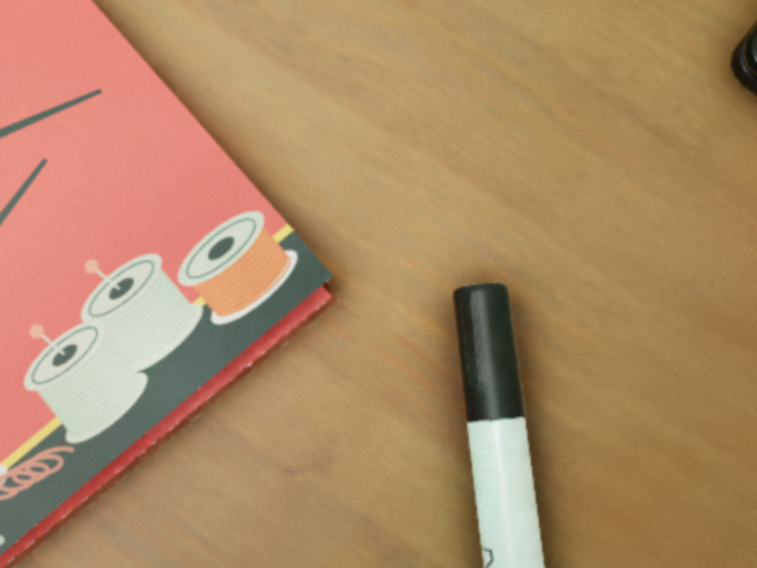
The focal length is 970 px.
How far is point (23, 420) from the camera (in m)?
0.248
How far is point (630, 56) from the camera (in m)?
0.271
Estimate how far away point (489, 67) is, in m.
0.271
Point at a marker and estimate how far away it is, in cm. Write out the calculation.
Position in the image: (508, 476)
Edges: (481, 553), (541, 545)
Size in pixels = √((541 − 481)² + (553 − 545)²) = 61 px
Actual size ≈ 1.5 cm
Depth = focal length × actual size / size in pixels = 970 × 1.5 / 61 = 23.9 cm
